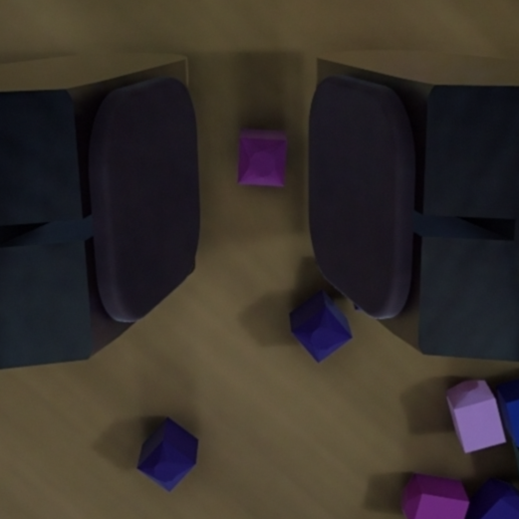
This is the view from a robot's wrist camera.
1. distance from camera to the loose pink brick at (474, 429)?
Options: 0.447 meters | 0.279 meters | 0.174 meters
0.174 meters
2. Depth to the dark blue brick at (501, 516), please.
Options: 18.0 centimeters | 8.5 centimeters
18.0 centimeters
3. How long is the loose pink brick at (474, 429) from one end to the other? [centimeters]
1.3 centimeters.
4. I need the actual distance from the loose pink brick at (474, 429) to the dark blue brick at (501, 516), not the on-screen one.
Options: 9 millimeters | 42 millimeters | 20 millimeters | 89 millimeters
20 millimeters
